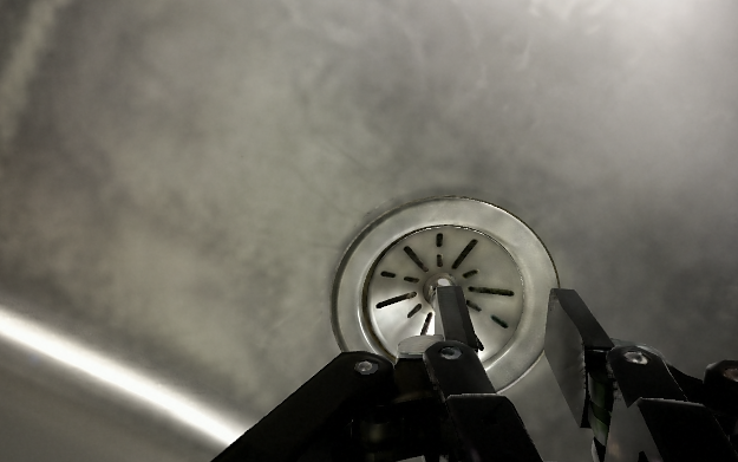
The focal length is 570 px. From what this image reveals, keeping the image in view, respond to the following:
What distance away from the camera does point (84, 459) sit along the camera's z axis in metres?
0.259

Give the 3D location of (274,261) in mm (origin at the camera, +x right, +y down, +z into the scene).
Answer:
(-47, 15, 283)

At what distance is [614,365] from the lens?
11.9 cm

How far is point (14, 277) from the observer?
11.20 inches

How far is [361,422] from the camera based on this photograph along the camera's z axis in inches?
4.85

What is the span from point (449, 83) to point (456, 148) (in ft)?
0.098

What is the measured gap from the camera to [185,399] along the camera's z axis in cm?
29.8

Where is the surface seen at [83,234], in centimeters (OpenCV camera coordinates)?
(-14.0, 0.2, 27.8)

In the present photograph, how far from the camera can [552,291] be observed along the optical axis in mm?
164

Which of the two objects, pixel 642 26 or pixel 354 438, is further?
pixel 642 26

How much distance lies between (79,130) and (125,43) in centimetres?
4.7

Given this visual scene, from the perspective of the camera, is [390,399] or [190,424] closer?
[390,399]

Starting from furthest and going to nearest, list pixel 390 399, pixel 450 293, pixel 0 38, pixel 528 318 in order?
pixel 528 318 > pixel 0 38 > pixel 450 293 > pixel 390 399

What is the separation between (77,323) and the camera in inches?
11.44

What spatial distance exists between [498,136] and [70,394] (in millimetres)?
243

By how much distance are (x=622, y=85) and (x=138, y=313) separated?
0.845 ft

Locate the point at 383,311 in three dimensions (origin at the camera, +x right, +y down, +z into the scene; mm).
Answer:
(8, 43, 305)

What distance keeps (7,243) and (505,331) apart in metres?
0.257

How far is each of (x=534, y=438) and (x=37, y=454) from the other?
0.243 metres

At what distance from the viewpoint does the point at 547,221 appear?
275 millimetres

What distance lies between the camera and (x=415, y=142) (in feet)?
0.868

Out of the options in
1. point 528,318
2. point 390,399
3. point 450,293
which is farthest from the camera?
point 528,318

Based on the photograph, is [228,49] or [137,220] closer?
[228,49]
